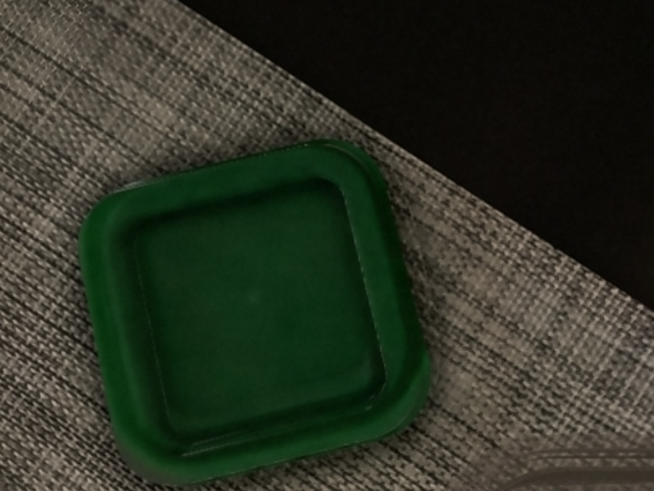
pixel (339, 119) ↔ the green square lid at pixel (184, 308) distance: 71 mm
the green square lid at pixel (184, 308) depth value: 189 mm
pixel (184, 285) z-depth: 191 mm
camera-to-pixel (200, 24) distance: 213 mm
depth reading for pixel (181, 60): 211 mm
